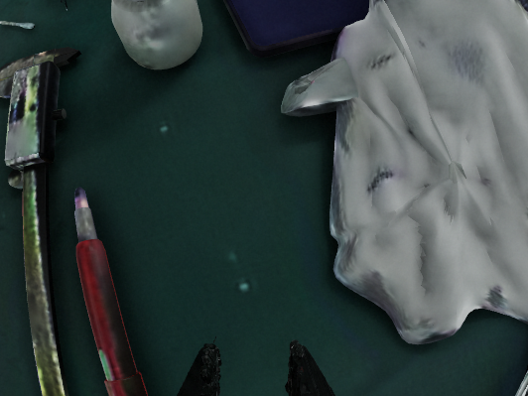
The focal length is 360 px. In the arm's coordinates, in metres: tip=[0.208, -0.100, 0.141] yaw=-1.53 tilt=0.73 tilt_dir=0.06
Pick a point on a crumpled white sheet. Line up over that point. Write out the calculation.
Crumpled white sheet: pixel (405, 198)
Going straight down, the gripper lands at: (251, 323)
Gap right in the image ≈ 0.068 m
Gap up in the image ≈ 0.057 m
Image right, in the arm's axes = (cos(yaw), sin(yaw)) = (cos(-1.53), sin(-1.53)) = (0.041, -0.999)
Image up, in the arm's axes = (-sin(yaw), cos(yaw)) = (0.999, 0.041)
Move = gap right × image right + gap up × image up = 0.068 × (0.041, -0.999) + 0.057 × (0.999, 0.041) = (0.060, -0.066) m
Goal = tip + move = (0.208, -0.100) + (0.060, -0.066) = (0.268, -0.166) m
Distance to move = √(0.060² + (-0.066)²) = 0.089 m
Already lined up (within 0.02 m)? 0.089 ≥ 0.02, so no
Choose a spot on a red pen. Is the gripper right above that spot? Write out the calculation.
Red pen: pixel (95, 266)
Going straight down, the gripper lands at: (251, 323)
Gap right in the image ≈ -0.073 m
Gap up in the image ≈ 0.027 m
Image right, in the arm's axes = (cos(yaw), sin(yaw)) = (cos(-1.53), sin(-1.53)) = (0.041, -0.999)
Image up, in the arm's axes = (-sin(yaw), cos(yaw)) = (0.999, 0.041)
Move = gap right × image right + gap up × image up = -0.073 × (0.041, -0.999) + 0.027 × (0.999, 0.041) = (0.024, 0.074) m
Goal = tip + move = (0.208, -0.100) + (0.024, 0.074) = (0.232, -0.026) m
Distance to move = √(0.024² + 0.074²) = 0.078 m
Lined up (within 0.02 m)? 0.078 ≥ 0.02, so no
